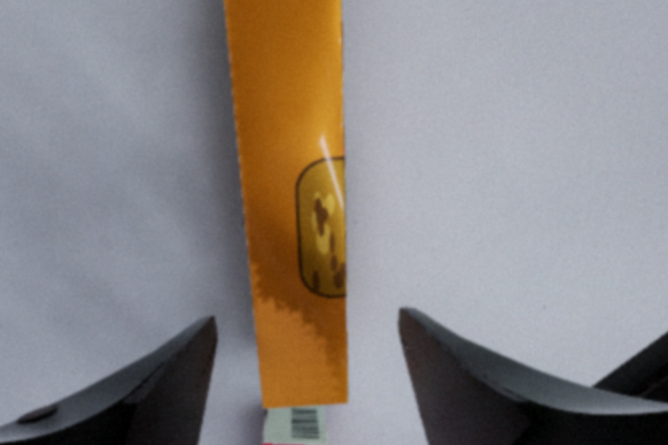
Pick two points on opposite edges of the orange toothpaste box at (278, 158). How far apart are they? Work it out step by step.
Actual size ≈ 3.9 cm
Edge pixels: (238, 160), (344, 156)
Size in pixels = √((344 − 238)² + (160 − 156)²) = 106 px
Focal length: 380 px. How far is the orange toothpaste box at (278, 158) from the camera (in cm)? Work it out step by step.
Distance = focal length × actual size ÷ size in pixels = 380 × 3.9 ÷ 106 = 14.0 cm
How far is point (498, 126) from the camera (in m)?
0.182
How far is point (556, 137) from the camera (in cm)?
18.4
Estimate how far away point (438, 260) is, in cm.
20.1
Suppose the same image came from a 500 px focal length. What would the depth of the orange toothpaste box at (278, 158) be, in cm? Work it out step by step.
Distance = focal length × actual size ÷ size in pixels = 500 × 3.9 ÷ 106 = 18.4 cm
